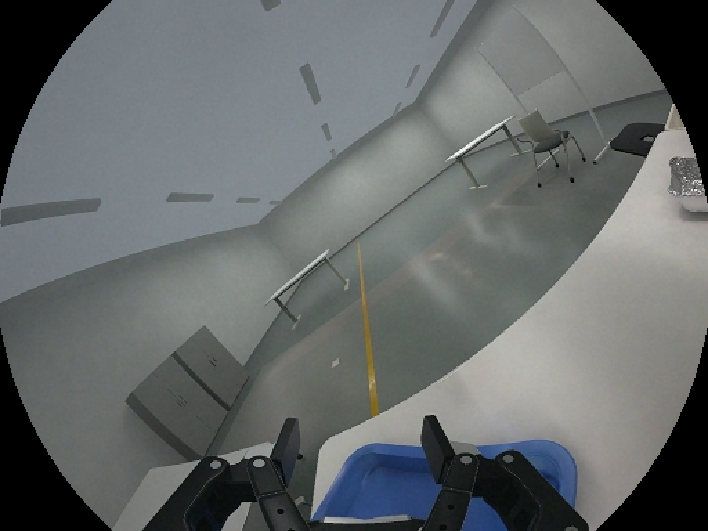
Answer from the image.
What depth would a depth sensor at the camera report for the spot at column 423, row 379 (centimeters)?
135
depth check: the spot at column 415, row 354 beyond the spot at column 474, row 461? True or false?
true
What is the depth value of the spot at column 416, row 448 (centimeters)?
23
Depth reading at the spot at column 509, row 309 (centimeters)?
130
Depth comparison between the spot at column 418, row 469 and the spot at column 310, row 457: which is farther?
spot at column 310, row 457
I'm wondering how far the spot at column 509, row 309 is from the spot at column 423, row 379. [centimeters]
69
